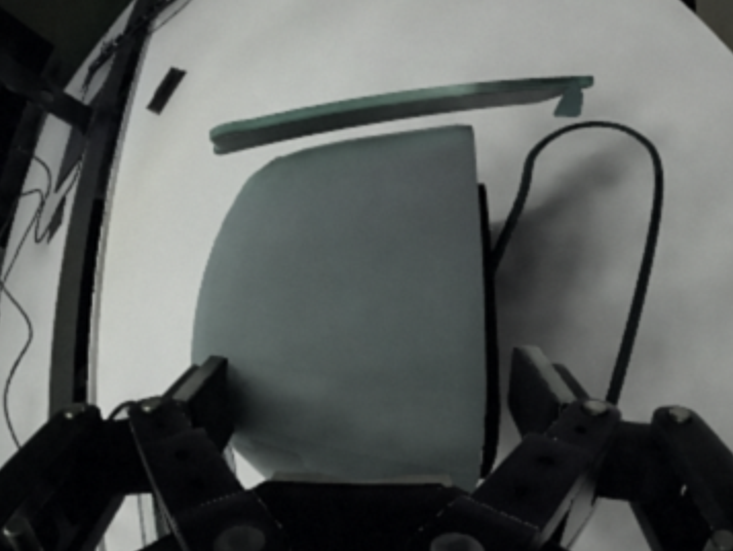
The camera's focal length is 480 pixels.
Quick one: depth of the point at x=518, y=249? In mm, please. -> About 254 millimeters.
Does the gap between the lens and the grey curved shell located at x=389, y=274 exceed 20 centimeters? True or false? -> False.
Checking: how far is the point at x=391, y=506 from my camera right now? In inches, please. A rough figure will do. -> Somewhere near 3 inches.
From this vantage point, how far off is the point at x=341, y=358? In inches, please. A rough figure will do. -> Roughly 5 inches.
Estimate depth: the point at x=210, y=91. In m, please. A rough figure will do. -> I'd say 0.56 meters.
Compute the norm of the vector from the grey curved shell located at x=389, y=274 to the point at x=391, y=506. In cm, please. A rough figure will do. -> Roughly 8 centimeters in a straight line.
